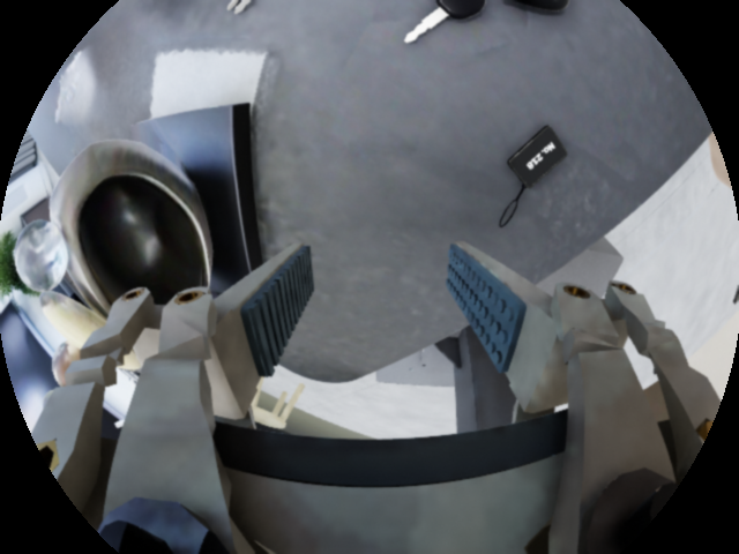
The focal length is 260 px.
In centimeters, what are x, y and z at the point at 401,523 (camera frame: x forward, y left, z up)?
(1.2, -0.2, -1.8)

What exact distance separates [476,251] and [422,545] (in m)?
0.085

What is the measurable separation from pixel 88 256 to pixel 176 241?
0.089 meters

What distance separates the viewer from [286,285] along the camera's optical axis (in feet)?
0.231

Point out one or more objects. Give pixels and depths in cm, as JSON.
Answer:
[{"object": "key tag", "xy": [545, 142], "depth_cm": 13.4}, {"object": "small wooden stool", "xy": [277, 421], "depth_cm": 122.5}, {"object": "black fob", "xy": [455, 10], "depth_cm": 8.9}]

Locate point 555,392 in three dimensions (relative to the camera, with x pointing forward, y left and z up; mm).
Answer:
(40, -39, -24)

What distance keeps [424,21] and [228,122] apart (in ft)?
0.479

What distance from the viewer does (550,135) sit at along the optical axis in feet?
0.427

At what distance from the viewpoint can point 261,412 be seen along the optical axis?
1.171 m

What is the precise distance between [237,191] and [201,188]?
0.038m

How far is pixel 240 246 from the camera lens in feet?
0.675

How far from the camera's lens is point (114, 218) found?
0.433 ft

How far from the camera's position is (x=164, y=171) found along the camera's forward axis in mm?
117

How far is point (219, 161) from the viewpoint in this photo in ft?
0.513

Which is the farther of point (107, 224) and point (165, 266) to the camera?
point (165, 266)

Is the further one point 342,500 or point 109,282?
point 109,282

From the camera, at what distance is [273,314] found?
5.9 centimetres
